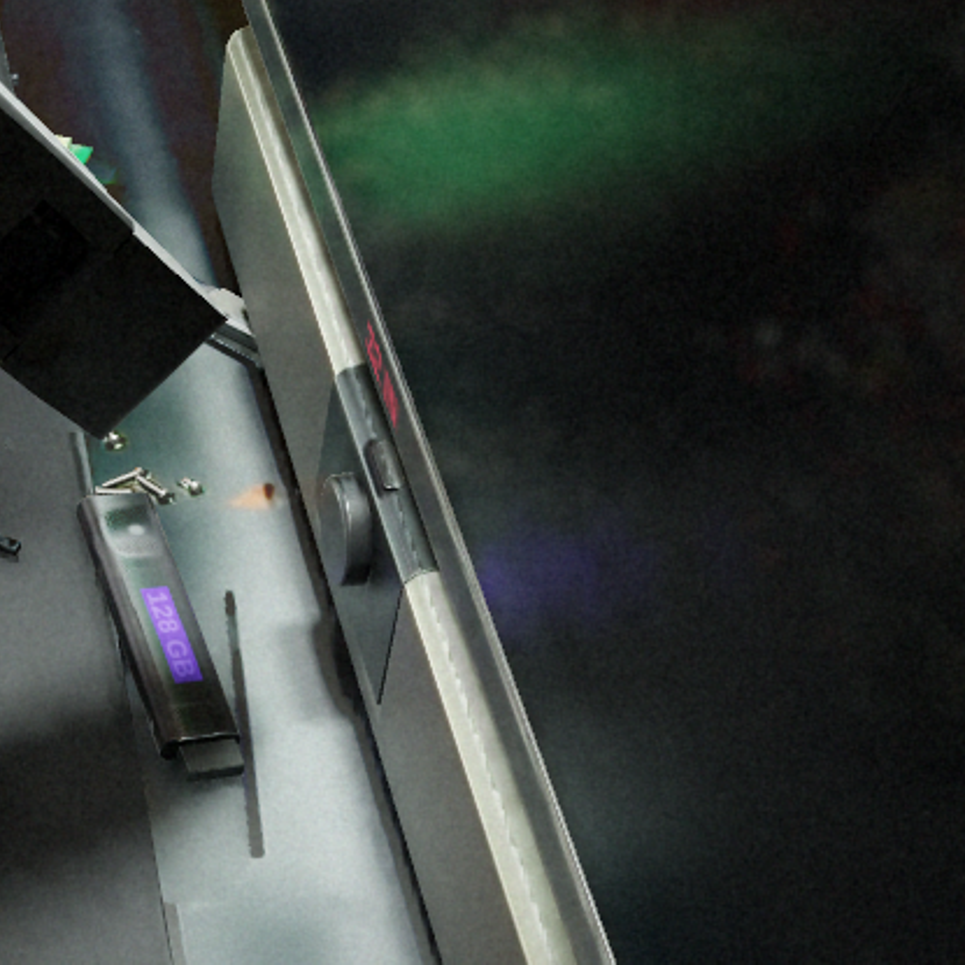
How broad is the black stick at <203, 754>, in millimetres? 21 mm
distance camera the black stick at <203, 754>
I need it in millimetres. 635 mm
